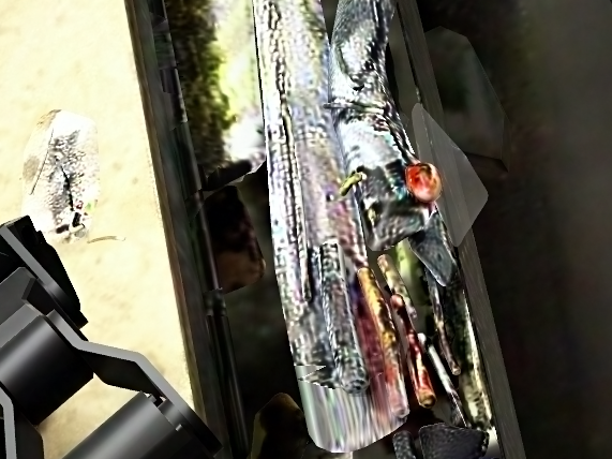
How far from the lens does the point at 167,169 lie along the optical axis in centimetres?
238.5

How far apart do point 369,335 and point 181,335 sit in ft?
0.615

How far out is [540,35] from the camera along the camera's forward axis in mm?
3494

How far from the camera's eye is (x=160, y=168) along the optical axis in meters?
2.336

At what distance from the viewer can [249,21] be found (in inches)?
100.52

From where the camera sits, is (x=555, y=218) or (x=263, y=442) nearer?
(x=263, y=442)

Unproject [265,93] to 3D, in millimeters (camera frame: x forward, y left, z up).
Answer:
(2509, 28, 92)

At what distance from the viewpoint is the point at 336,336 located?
2.360m

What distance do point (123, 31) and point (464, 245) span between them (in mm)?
264

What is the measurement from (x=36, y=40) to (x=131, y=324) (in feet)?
0.847

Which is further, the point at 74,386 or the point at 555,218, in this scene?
the point at 555,218

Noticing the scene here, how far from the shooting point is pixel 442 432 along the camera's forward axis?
7.655ft

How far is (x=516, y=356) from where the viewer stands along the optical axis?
3.294m

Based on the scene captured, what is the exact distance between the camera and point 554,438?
322.7cm

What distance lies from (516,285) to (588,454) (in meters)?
0.205

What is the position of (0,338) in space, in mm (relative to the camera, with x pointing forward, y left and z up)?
(1828, 151, -54)

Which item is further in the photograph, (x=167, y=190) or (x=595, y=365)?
(x=595, y=365)
